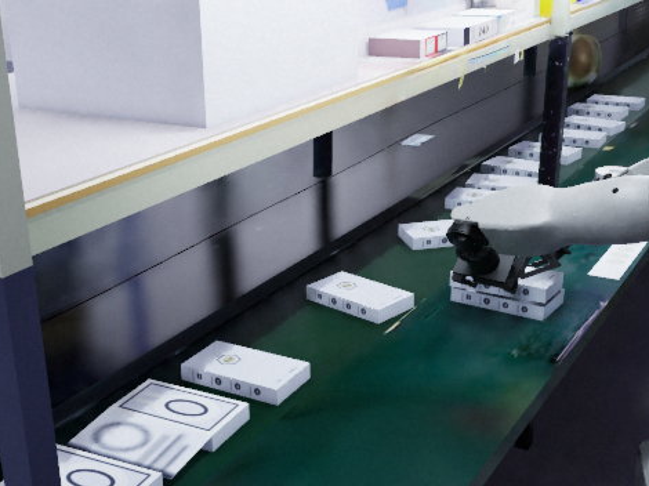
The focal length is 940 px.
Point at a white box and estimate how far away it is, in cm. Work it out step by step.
Position in the image: (514, 308)
Opposite edges: (462, 303), (560, 304)
Span in the image = sqrt((560 - 462)^2 + (304 - 303)^2) = 98 px
Physical span ≈ 18.6 cm
Depth = focal length * physical span / span in the image = 940 * 18.6 / 98 = 178.4 cm
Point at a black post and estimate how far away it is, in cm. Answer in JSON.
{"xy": [554, 69], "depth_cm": 231.6}
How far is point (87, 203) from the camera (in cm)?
101.8
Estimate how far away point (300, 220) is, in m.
2.415
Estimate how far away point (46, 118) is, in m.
1.346
